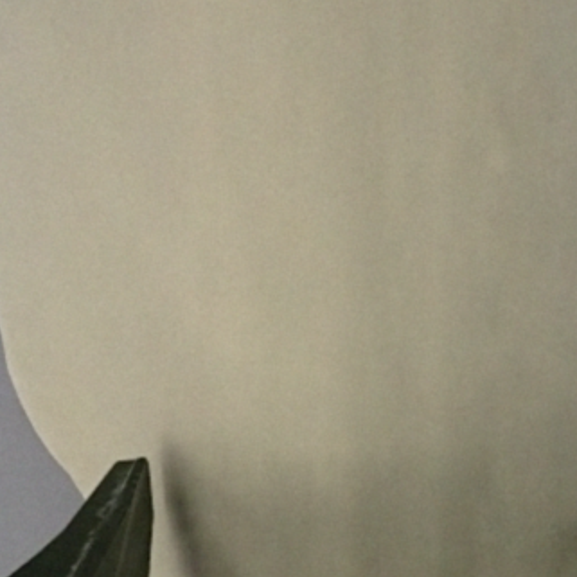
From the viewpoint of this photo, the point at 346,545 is 18 centimetres away.
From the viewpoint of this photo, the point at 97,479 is 27 centimetres away.
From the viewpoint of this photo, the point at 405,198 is 17 centimetres away.
